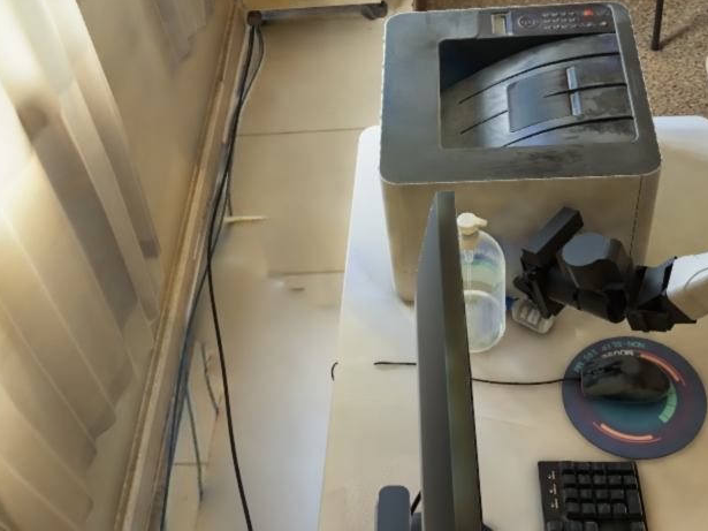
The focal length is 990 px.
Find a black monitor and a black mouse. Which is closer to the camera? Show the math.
Black monitor: pixel (439, 415), depth ≈ 86.7 cm
Black mouse: pixel (625, 378), depth ≈ 134.2 cm
Depths: 86.7 < 134.2
Closer to the camera: black monitor
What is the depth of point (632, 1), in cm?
312.8
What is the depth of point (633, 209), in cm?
134.0
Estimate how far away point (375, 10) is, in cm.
304.8
